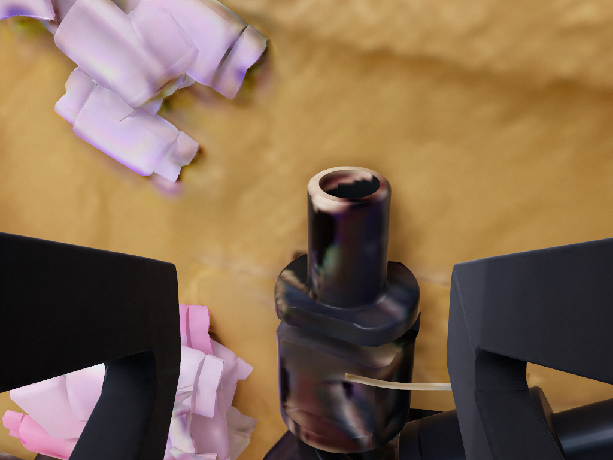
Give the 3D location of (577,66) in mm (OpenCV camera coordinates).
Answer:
(39, -24, 101)

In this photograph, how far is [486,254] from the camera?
0.432 ft

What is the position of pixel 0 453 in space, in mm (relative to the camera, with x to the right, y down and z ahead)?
(-80, 59, 184)

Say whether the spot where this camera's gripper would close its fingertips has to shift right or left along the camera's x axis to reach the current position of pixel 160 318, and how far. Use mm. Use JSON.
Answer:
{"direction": "left", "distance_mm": 18}

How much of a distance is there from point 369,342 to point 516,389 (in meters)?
0.046

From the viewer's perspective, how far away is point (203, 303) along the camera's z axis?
15.1 cm

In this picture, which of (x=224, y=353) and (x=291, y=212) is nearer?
(x=291, y=212)

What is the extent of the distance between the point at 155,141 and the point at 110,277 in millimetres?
66

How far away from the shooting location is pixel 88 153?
0.134 metres

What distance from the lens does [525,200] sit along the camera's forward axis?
0.412 feet

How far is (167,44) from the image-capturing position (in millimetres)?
113

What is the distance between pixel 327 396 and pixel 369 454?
0.104 ft

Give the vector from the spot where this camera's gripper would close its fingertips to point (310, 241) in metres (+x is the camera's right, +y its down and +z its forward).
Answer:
(0.000, -0.009, 0.030)

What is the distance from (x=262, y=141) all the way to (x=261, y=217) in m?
0.016

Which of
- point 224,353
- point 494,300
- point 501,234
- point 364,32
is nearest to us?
point 494,300

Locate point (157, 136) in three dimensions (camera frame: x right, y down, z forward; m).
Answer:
(-0.026, -0.017, 0.124)

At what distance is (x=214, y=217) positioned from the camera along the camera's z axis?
0.450 feet

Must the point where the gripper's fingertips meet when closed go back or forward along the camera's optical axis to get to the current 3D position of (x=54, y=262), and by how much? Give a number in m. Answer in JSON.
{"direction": "back", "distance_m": 0.042}

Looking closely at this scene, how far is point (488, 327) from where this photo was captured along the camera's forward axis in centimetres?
7.3

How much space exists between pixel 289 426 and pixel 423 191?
0.054m

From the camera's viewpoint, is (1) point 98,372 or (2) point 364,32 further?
(1) point 98,372

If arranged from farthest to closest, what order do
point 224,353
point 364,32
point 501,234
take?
1. point 224,353
2. point 501,234
3. point 364,32

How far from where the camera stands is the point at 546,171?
0.121 metres

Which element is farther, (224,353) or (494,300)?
(224,353)

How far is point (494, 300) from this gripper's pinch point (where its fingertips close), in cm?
2.9

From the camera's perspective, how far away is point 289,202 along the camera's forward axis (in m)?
0.135

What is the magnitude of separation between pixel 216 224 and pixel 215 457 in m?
0.047
